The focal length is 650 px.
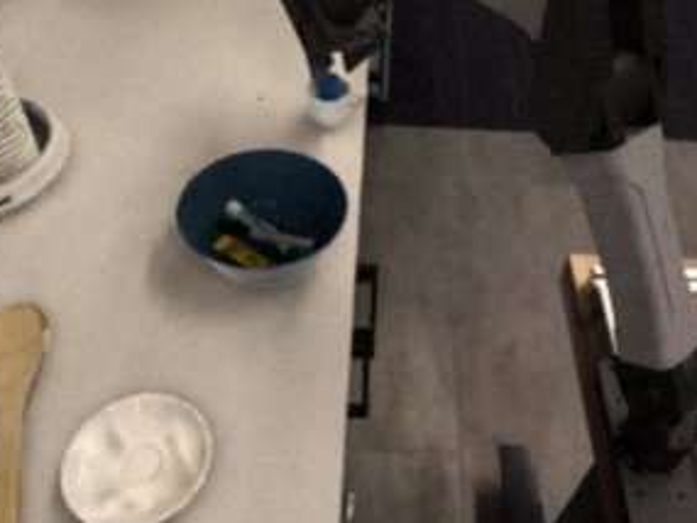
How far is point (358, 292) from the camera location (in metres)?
1.77

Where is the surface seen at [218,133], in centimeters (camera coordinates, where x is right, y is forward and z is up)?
(-16.8, 86.8, 16.8)

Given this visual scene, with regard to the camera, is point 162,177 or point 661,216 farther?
point 162,177

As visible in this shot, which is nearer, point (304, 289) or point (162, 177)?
point (304, 289)

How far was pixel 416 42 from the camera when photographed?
8.514 ft

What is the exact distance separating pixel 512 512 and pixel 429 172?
45.52 inches

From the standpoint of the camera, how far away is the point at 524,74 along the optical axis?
2459mm

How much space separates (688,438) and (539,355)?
1.08m

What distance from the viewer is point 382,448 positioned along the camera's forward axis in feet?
4.84

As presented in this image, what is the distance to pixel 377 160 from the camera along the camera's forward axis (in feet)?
6.99

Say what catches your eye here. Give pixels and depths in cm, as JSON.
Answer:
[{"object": "wooden spoon", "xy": [18, 365], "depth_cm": 63.2}, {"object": "blue bowl", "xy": [272, 191], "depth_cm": 76.7}, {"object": "small white plate", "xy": [133, 436], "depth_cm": 58.2}]

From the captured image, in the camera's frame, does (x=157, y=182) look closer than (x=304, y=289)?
No

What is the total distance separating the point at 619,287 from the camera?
53.1 cm

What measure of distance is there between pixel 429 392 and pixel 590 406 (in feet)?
2.71

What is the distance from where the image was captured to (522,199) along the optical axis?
2.01 metres

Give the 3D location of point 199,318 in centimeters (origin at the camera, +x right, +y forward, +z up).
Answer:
(-15.1, 67.3, -5.9)

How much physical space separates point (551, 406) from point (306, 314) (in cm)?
105.8

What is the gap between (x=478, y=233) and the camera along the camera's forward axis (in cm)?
191.5
